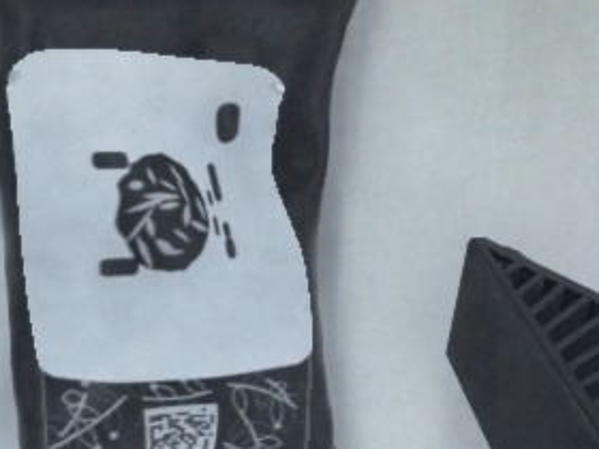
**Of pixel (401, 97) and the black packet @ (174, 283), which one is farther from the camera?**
Pixel (401, 97).

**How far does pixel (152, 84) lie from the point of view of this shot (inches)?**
5.2 in.

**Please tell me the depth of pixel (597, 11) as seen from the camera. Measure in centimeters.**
17.2 cm.

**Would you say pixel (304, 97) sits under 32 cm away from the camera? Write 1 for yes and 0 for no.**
1

